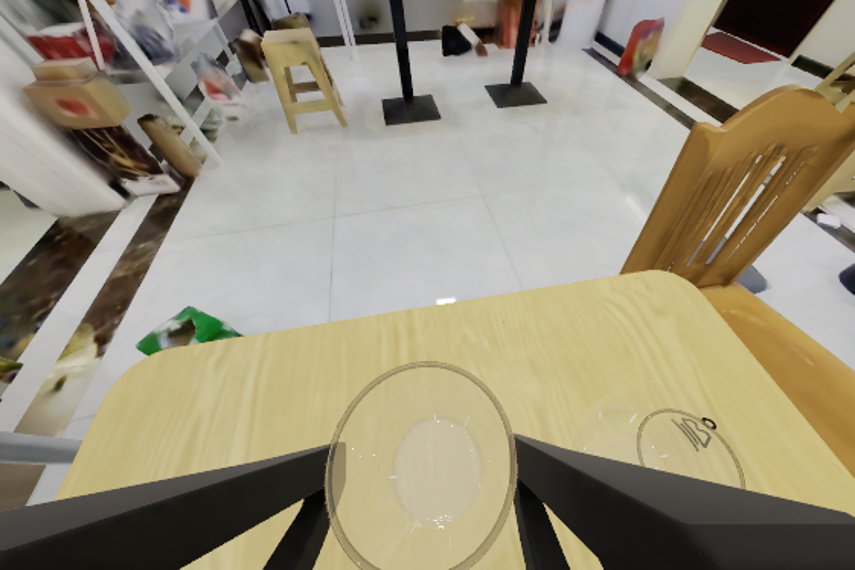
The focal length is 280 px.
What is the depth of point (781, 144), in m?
0.481
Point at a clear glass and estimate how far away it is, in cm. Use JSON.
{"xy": [416, 427], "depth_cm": 14.6}
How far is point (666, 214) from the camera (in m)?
0.475
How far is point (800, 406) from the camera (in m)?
0.567
